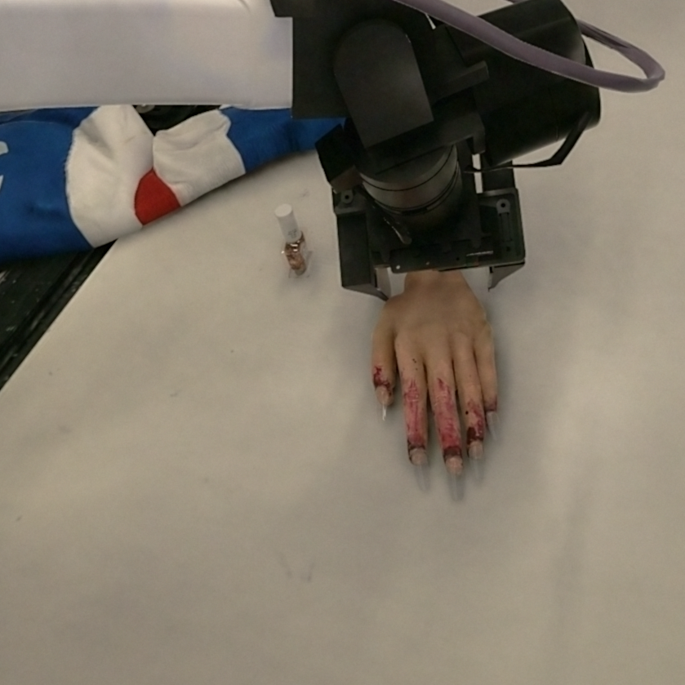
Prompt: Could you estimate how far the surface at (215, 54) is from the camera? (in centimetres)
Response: Somewhere near 29.3 cm.

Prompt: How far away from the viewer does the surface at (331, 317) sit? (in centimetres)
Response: It's about 57.3 cm away.

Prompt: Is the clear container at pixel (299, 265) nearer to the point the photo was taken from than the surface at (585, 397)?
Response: No.

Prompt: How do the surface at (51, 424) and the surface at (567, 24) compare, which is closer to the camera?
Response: Pretty sure it's the surface at (567, 24).

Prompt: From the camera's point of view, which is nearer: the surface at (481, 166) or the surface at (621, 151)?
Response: I'd say the surface at (481, 166).

